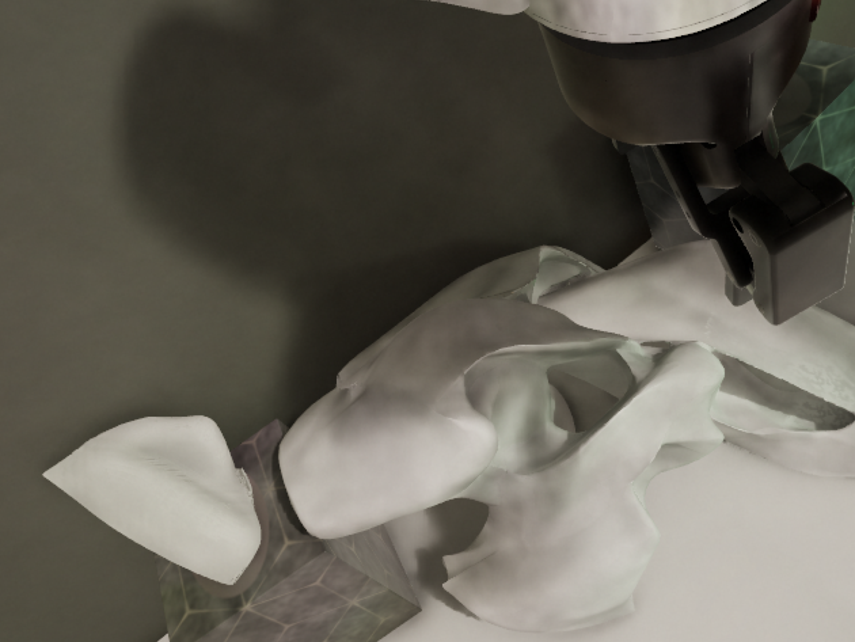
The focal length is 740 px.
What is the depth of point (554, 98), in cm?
48.2
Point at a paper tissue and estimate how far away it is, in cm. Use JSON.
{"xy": [175, 468], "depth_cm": 45.5}
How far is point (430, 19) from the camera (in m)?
0.41
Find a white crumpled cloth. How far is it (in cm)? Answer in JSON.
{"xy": [429, 417], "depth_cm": 32.9}
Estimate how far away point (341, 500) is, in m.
0.38
